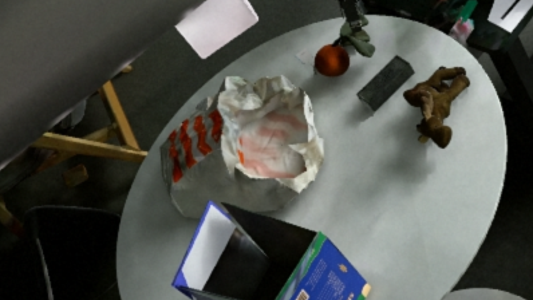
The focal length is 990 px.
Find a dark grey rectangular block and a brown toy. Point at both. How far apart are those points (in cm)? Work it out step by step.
Dark grey rectangular block: at (382, 94), depth ~ 209.8 cm
Brown toy: at (426, 97), depth ~ 194.8 cm
Difference in the image plane ~ 7.8 cm
Depth difference = 209.8 - 194.8 = 15.0 cm
Distance = sqrt(difference in the image plane**2 + depth difference**2) = sqrt(7.8**2 + 15.0**2) = 16.9 cm
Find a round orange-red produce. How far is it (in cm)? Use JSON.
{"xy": [327, 62], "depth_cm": 217.5}
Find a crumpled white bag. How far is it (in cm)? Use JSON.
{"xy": [252, 178], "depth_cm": 205.2}
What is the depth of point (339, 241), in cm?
194.7
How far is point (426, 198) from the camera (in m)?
1.915
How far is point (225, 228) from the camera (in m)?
1.867
